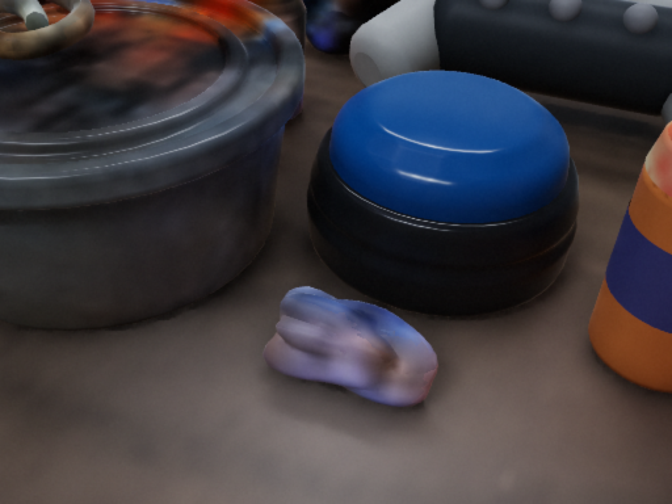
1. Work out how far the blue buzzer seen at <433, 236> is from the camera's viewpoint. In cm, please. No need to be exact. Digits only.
20
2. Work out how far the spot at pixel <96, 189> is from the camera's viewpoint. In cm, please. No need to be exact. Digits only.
17
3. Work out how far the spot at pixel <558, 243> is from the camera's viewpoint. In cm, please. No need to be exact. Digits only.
22
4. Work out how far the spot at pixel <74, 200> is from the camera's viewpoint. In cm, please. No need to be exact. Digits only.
17
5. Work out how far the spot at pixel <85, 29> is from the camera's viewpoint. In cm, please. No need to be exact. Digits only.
22
